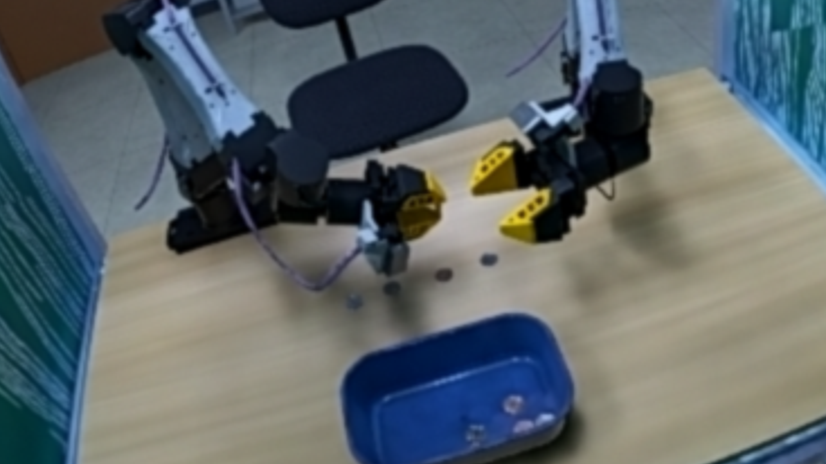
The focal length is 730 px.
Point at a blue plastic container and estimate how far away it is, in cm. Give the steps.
Location: (444, 393)
Edges: (346, 430), (566, 366)
Apparent size = sqrt((566 - 346)**2 + (430 - 366)**2) = 229 px
Actual size ~ 24.6 cm
Distance = focal length * actual size / apparent size = 730 * 24.6 / 229 = 78.4 cm
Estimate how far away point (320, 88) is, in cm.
194.3
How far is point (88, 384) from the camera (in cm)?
91.9
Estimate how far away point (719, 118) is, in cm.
116.2
